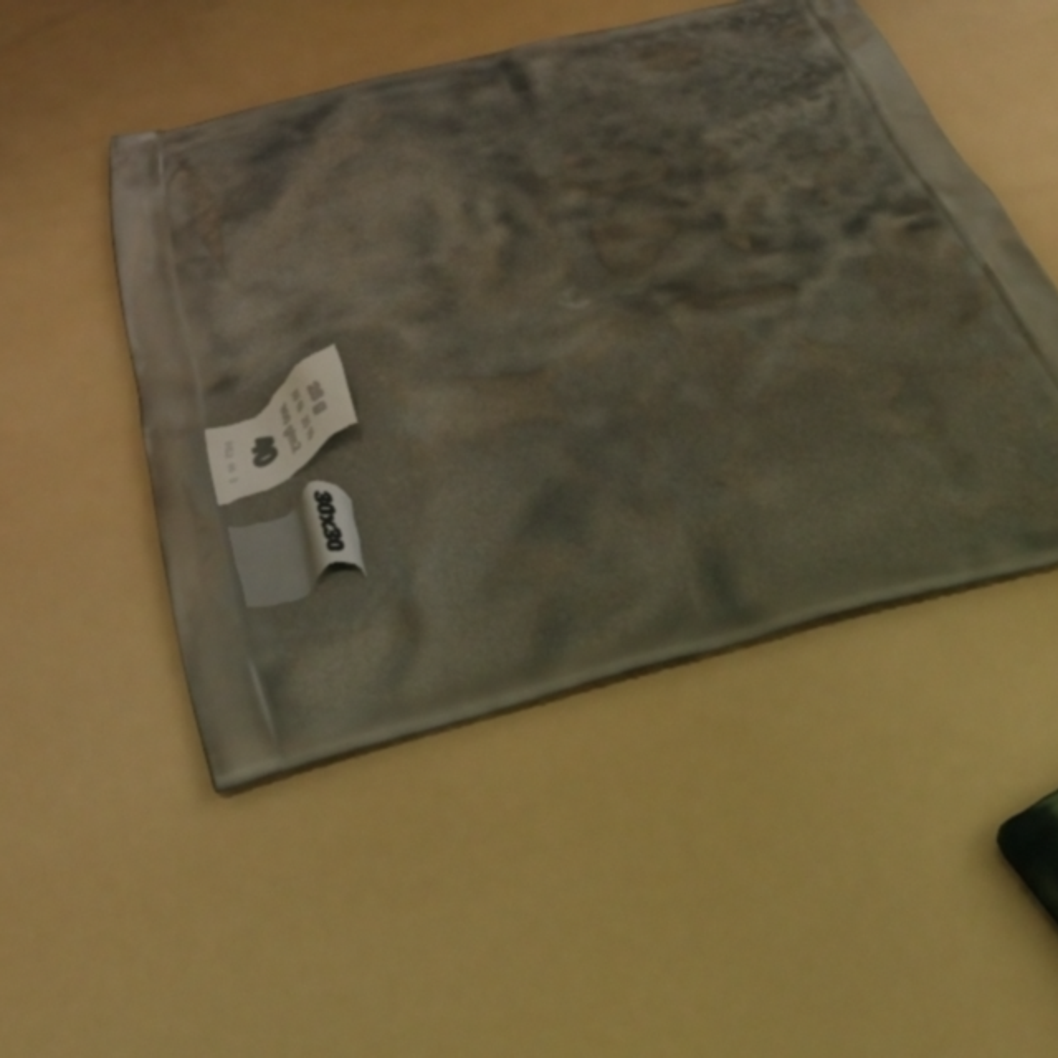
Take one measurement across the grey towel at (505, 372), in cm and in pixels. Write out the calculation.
True span ≈ 30.6 cm
Edges: (149, 468), (1021, 235)
Apparent span = √((1021 - 149)² + (468 - 235)²) = 903 px
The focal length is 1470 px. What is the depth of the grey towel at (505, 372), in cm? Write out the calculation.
Depth = focal length × true span / apparent span = 1470 × 30.6 / 903 = 49.8 cm
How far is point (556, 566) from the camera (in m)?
0.442
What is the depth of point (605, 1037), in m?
0.363
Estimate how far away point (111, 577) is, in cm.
45.6
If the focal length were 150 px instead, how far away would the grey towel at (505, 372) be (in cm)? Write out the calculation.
Depth = focal length × true span / apparent span = 150 × 30.6 / 903 = 5.1 cm
